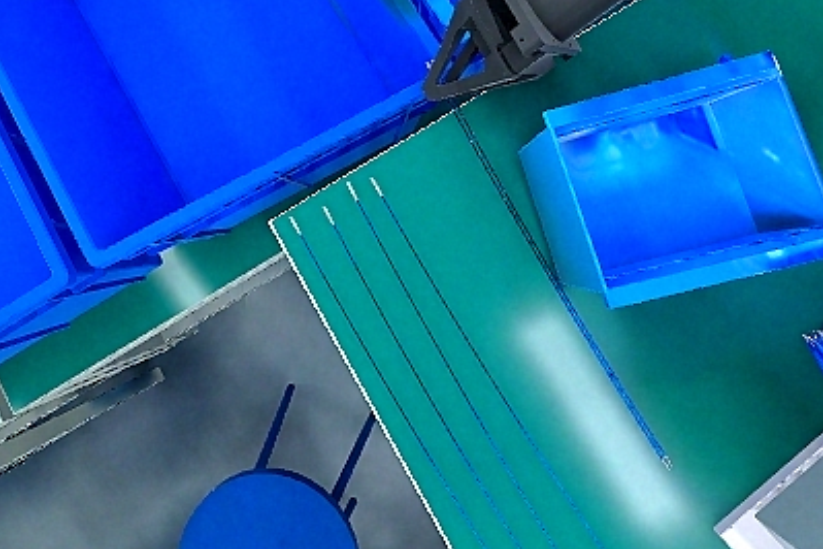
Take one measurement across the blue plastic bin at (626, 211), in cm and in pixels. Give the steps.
Actual span ≈ 13.0 cm
Opposite edges: (647, 84), (710, 284)
Apparent span = √((710 − 647)² + (284 − 84)²) = 210 px
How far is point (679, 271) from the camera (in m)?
0.274
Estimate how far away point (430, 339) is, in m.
0.361
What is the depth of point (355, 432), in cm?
116.3
